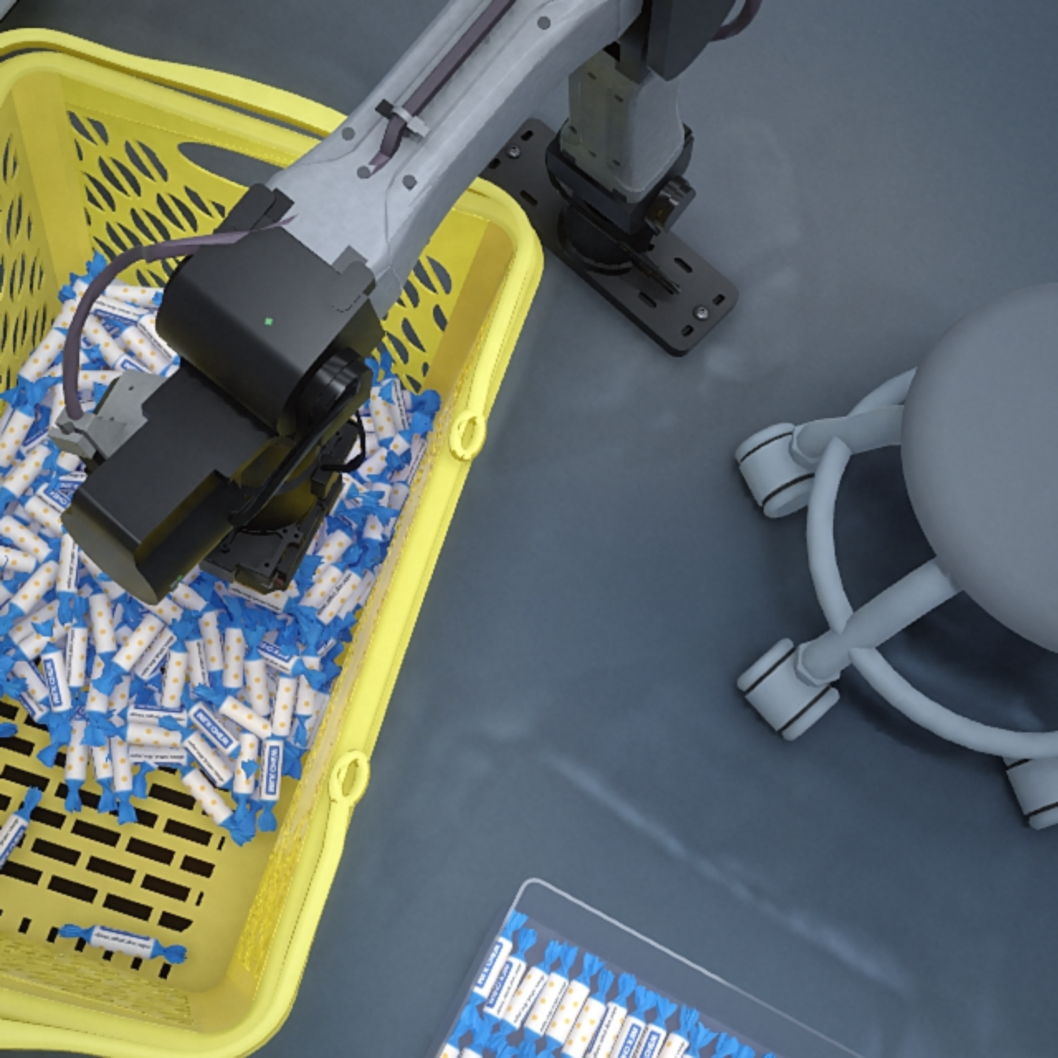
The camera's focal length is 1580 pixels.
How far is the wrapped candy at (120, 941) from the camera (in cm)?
88.5
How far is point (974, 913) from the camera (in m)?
0.979
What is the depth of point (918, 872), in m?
0.983
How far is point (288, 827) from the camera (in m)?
0.851
